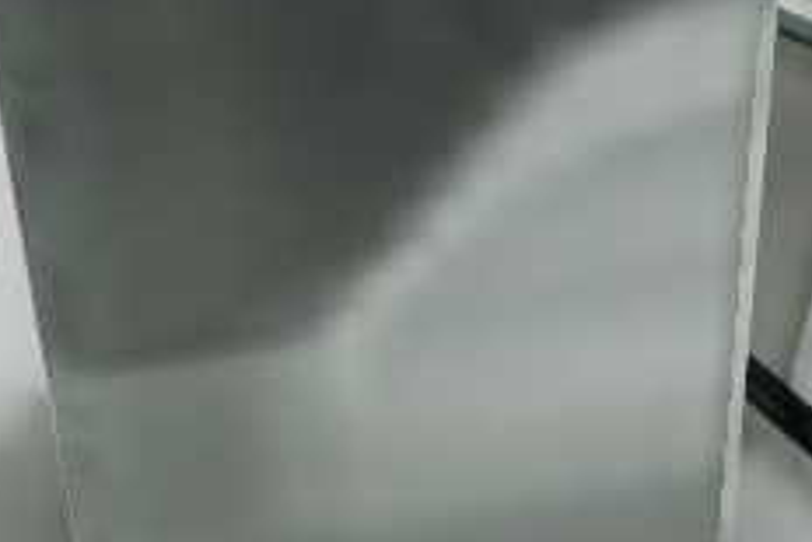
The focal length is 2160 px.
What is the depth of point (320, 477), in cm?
18.2
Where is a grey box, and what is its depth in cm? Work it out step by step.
Location: (442, 47)
Endpoints: (10, 191), (766, 128)
Apparent size = √((766 - 10)² + (191 - 128)²) = 759 px
True size ≈ 5.8 cm
Distance from the camera = focal length · true size / apparent size = 2160 · 5.8 / 759 = 16.5 cm
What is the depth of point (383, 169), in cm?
16.4
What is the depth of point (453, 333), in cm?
17.6
